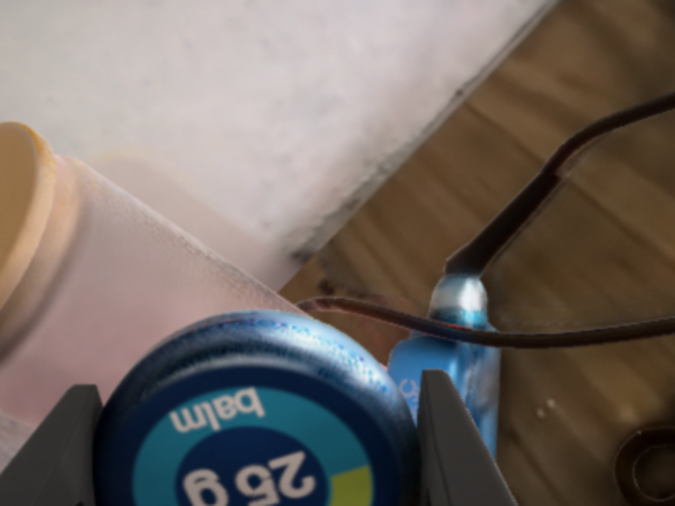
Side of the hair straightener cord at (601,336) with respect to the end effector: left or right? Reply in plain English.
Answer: Hmm, right.
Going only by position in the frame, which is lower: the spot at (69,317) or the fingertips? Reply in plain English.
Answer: In the frame, the fingertips appear lower than the spot at (69,317).
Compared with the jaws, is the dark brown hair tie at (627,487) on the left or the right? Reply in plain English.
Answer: Right, judging by the image.
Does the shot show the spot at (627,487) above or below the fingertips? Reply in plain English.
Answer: In the shot, the spot at (627,487) is below the fingertips.
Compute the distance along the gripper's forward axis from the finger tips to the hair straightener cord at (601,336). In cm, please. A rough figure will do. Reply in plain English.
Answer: Approximately 11 centimetres.
